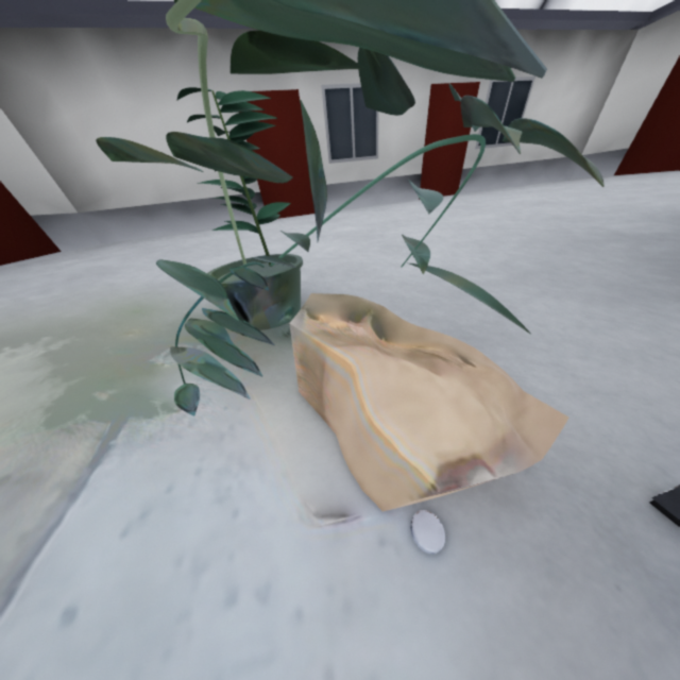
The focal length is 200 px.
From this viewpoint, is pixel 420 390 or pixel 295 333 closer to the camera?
pixel 420 390

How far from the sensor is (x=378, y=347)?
0.273 meters

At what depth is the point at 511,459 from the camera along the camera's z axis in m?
0.196

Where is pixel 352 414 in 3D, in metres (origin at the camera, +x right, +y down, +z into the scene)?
(0.016, 0.097, 0.258)

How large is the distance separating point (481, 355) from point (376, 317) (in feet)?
0.574

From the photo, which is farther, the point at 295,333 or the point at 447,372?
the point at 295,333

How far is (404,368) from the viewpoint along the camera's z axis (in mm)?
252

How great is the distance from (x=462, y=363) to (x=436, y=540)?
0.212 metres

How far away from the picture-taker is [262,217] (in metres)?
0.692

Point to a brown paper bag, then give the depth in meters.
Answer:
(470, 424), 0.199 meters

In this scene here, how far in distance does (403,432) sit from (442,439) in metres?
0.036

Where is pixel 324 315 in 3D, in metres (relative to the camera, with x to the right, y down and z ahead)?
(-0.027, -0.043, 0.346)

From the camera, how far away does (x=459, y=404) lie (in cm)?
21.3

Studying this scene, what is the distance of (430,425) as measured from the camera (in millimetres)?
198

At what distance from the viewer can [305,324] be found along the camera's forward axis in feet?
1.070

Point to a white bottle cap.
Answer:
(421, 525)

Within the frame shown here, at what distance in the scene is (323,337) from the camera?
0.290 m

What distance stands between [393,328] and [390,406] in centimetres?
18.3

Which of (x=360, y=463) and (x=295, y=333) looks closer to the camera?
(x=360, y=463)
